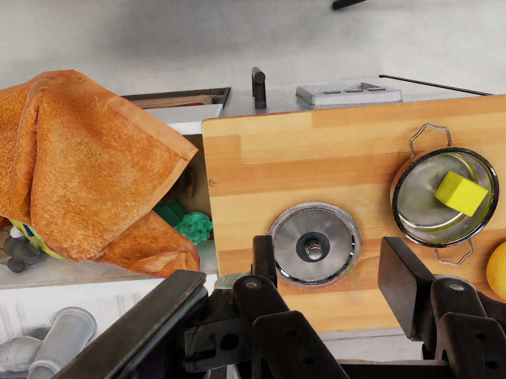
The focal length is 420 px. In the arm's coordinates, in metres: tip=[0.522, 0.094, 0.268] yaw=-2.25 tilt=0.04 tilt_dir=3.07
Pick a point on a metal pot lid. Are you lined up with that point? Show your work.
Metal pot lid: pixel (313, 230)
Where the gripper would land: (278, 134)
Gap right in the image ≈ 0.038 m
Gap up in the image ≈ -0.098 m
Image right, in the arm's axes = (cos(yaw), sin(yaw)) = (cos(-2.25), sin(-2.25)) = (-0.628, -0.778)
Image up, in the arm's axes = (-sin(yaw), cos(yaw)) = (0.778, -0.628)
Move = gap right * image right + gap up * image up = 0.038 * (-0.628, -0.778) + (-0.098) * (0.778, -0.628) = (-0.100, 0.032) m
Target = tip + move = (0.522, 0.094) + (-0.100, 0.032) = (0.422, 0.126) m
Distance to move = sqrt((-0.100)^2 + 0.032^2) = 0.105 m
Lined up (within 0.02 m)? 0.105 >= 0.02, so no
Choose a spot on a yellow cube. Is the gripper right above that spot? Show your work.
Yellow cube: pixel (460, 190)
Where the gripper would land: (278, 134)
Gap right in the image ≈ 0.167 m
Gap up in the image ≈ -0.046 m
Image right, in the arm's axes = (cos(yaw), sin(yaw)) = (cos(-2.25), sin(-2.25)) = (-0.628, -0.778)
Image up, in the arm's axes = (-sin(yaw), cos(yaw)) = (0.778, -0.628)
Move = gap right * image right + gap up * image up = 0.167 * (-0.628, -0.778) + (-0.046) * (0.778, -0.628) = (-0.141, -0.101) m
Target = tip + move = (0.522, 0.094) + (-0.141, -0.101) = (0.381, -0.007) m
Distance to move = sqrt((-0.141)^2 + (-0.101)^2) = 0.173 m
Lined up (within 0.02 m)? 0.173 >= 0.02, so no
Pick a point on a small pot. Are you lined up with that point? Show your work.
Small pot: pixel (419, 214)
Where the gripper would land: (278, 134)
Gap right in the image ≈ 0.146 m
Gap up in the image ≈ -0.082 m
Image right, in the arm's axes = (cos(yaw), sin(yaw)) = (cos(-2.25), sin(-2.25)) = (-0.628, -0.778)
Image up, in the arm's axes = (-sin(yaw), cos(yaw)) = (0.778, -0.628)
Move = gap right * image right + gap up * image up = 0.146 * (-0.628, -0.778) + (-0.082) * (0.778, -0.628) = (-0.155, -0.062) m
Target = tip + move = (0.522, 0.094) + (-0.155, -0.062) = (0.367, 0.032) m
Distance to move = sqrt((-0.155)^2 + (-0.062)^2) = 0.167 m
Lined up (within 0.02 m)? 0.167 >= 0.02, so no
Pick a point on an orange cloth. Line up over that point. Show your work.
Orange cloth: pixel (104, 193)
Where the gripper would land: (278, 134)
Gap right in the image ≈ -0.162 m
Gap up in the image ≈ -0.052 m
Image right, in the arm's axes = (cos(yaw), sin(yaw)) = (cos(-2.25), sin(-2.25)) = (-0.628, -0.778)
Image up, in the arm's axes = (-sin(yaw), cos(yaw)) = (0.778, -0.628)
Move = gap right * image right + gap up * image up = -0.162 * (-0.628, -0.778) + (-0.052) * (0.778, -0.628) = (0.061, 0.159) m
Target = tip + move = (0.522, 0.094) + (0.061, 0.159) = (0.583, 0.253) m
Distance to move = sqrt(0.061^2 + 0.159^2) = 0.170 m
Lined up already (within 0.02 m)? 0.170 >= 0.02, so no
